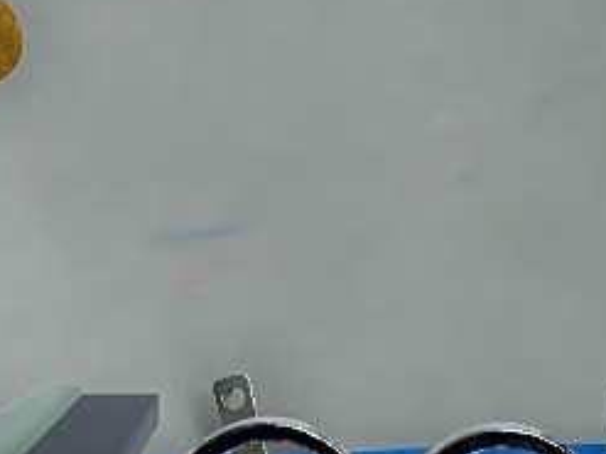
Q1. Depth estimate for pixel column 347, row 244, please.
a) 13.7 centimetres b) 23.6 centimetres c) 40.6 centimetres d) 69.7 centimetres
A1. b) 23.6 centimetres

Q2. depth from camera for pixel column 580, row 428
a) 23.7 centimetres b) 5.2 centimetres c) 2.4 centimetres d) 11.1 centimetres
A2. a) 23.7 centimetres

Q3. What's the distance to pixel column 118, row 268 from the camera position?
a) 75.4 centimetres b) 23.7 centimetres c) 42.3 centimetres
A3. b) 23.7 centimetres

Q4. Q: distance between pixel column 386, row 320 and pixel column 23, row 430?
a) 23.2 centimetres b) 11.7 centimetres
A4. b) 11.7 centimetres

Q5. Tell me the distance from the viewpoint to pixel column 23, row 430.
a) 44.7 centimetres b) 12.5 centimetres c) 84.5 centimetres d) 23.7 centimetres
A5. b) 12.5 centimetres

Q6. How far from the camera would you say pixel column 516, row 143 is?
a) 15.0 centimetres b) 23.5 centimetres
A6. b) 23.5 centimetres

